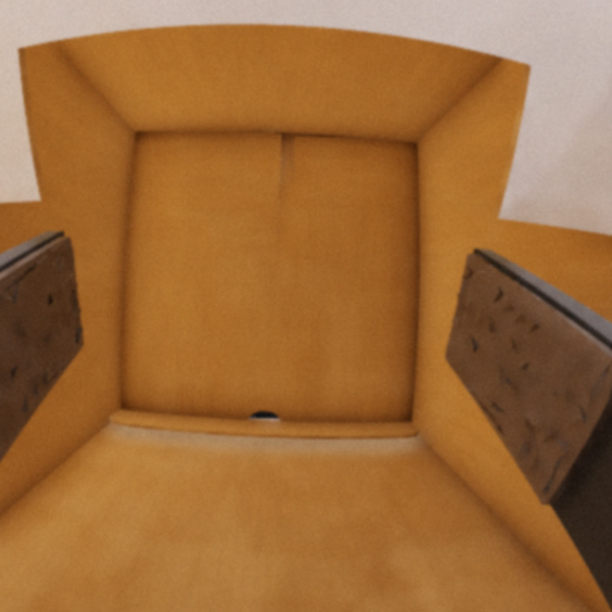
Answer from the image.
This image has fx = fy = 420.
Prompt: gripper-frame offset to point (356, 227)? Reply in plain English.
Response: Using the gripper's own axes, the move from the fingertips to point (356, 227) is 2.1 in to the right, 0.8 in down and 6.3 in forward.

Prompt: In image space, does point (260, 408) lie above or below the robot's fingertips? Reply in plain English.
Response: In the shot, point (260, 408) is below the robot's fingertips.

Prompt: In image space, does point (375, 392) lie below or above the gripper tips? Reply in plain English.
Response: Point (375, 392) appears below the gripper tips in the photo.

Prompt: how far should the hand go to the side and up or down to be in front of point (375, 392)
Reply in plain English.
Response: To aim the arm at point (375, 392), jog it 2.5 in to the right and 4.3 in down.

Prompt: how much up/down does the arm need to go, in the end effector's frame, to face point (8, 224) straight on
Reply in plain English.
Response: In the wrist camera image, the vertical offset of point (8, 224) from the gripper's pointing line is 0.3 in up.

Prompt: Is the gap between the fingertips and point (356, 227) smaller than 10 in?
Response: yes

